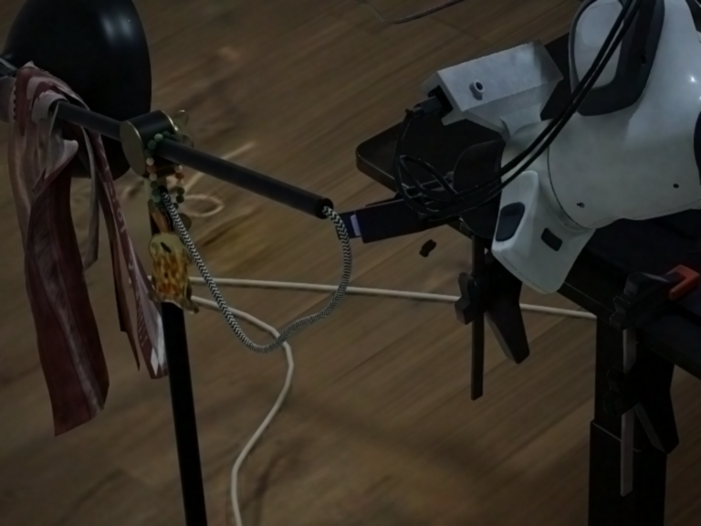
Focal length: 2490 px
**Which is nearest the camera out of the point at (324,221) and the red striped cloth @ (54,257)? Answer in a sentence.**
That would be the red striped cloth @ (54,257).

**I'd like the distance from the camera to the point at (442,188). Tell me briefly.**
1.94 m or so.

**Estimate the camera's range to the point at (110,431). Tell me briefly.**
About 3.59 m from the camera.

